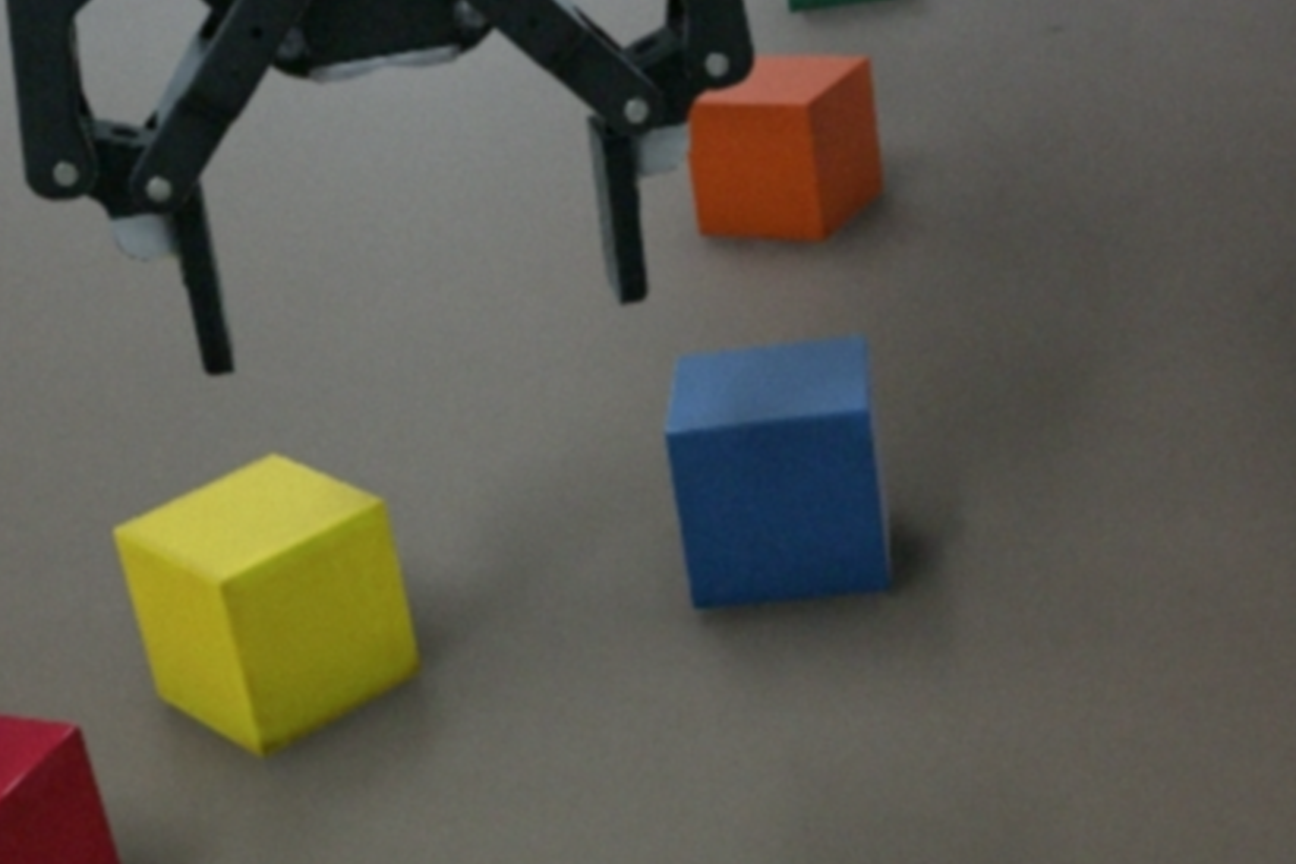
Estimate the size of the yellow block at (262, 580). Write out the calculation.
Actual span ≈ 6.8 cm
Edges: (214, 479), (329, 721)
Span in pixels = √((329 − 214)² + (721 − 479)²) = 268 px
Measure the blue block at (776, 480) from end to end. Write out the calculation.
Actual span ≈ 6.6 cm
Edges: (761, 347), (791, 598)
Span in pixels = √((791 − 761)² + (598 − 347)²) = 253 px
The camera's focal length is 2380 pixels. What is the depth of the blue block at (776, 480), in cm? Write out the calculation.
Depth = focal length × actual span / span in pixels = 2380 × 6.6 / 253 = 62.1 cm
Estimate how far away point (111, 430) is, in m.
0.764
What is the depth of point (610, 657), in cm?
58.0
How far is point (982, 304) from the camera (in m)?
0.743
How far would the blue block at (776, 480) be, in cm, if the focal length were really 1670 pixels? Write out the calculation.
Depth = focal length × actual span / span in pixels = 1670 × 6.6 / 253 = 43.6 cm
